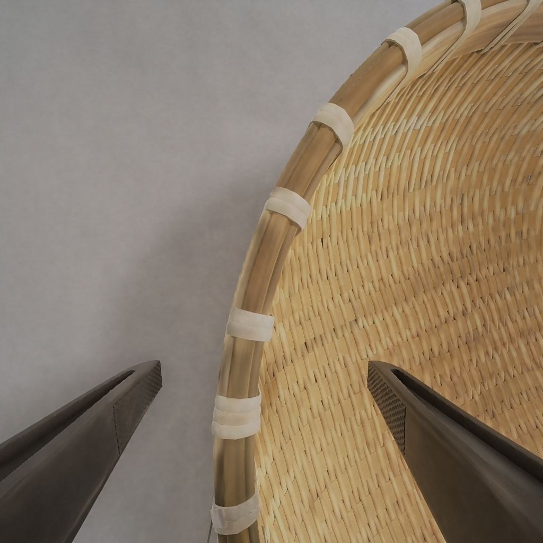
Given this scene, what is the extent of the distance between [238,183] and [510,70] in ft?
0.44

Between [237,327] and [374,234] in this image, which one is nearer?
[237,327]

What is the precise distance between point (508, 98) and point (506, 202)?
0.215 ft

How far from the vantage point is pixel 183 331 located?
0.14 metres

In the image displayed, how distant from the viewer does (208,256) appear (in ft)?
0.49

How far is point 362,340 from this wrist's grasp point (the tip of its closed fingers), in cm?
8.0

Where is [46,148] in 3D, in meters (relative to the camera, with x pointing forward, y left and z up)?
(0.139, 0.116, 0.063)

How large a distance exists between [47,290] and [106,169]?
6.8 centimetres

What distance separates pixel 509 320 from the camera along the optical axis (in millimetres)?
177

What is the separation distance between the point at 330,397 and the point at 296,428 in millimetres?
25

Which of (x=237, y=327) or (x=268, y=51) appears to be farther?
(x=268, y=51)

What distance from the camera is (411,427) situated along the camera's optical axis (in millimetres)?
63

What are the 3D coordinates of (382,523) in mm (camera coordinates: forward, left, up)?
(140, -57, -130)

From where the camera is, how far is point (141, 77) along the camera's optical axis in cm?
15.2

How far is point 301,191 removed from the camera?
0.06 metres

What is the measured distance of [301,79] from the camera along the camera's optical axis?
0.568 feet

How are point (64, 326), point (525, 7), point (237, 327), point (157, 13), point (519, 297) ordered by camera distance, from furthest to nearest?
point (519, 297), point (157, 13), point (64, 326), point (525, 7), point (237, 327)

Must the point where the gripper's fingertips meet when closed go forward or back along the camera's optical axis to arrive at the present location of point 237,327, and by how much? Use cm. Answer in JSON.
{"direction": "back", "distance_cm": 3.0}

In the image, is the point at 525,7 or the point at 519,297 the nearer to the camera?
the point at 525,7

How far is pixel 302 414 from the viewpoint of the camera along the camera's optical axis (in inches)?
5.22

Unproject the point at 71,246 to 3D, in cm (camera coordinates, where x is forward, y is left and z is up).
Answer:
(13.7, 10.2, 1.3)

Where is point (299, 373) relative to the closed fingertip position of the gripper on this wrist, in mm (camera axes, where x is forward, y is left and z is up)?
(43, -16, -16)

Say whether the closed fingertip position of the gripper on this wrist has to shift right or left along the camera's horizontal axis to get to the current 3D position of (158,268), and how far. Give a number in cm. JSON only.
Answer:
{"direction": "left", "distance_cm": 5.9}

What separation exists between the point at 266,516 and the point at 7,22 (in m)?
0.26

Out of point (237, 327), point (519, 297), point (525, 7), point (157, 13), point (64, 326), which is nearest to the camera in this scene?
point (237, 327)

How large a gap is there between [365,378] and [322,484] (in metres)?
0.06

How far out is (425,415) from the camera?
5.8 centimetres
